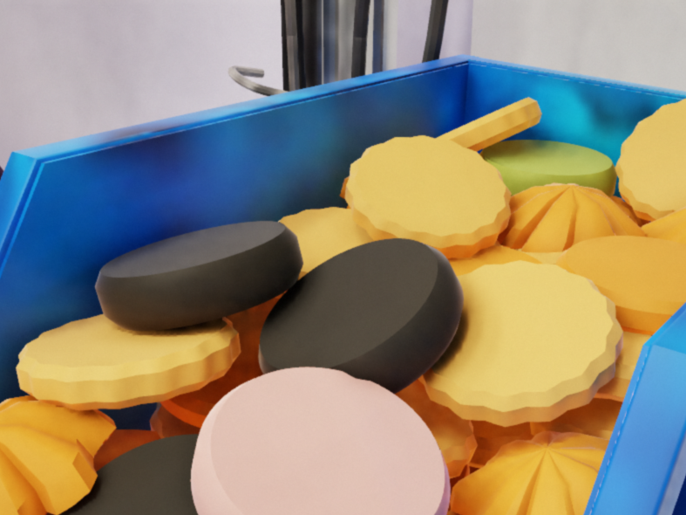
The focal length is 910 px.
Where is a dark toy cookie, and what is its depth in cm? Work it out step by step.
Pixel: (227, 262)
Edge pixels: (99, 301), (300, 251)
Size in the image = sqrt((300 - 99)**2 + (301 - 251)**2) = 207 px
True size ~ 4.4 cm
Depth = focal length * true size / size in the image = 910 * 4.4 / 207 = 19.3 cm
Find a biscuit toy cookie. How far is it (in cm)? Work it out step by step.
Pixel: (56, 368)
Edge pixels: (17, 364), (236, 358)
Size in the image = sqrt((236 - 17)**2 + (364 - 358)**2) = 219 px
True size ~ 4.3 cm
Depth = focal length * true size / size in the image = 910 * 4.3 / 219 = 17.9 cm
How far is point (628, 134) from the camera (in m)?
0.305
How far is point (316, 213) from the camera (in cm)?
26.2
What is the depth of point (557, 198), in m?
0.252
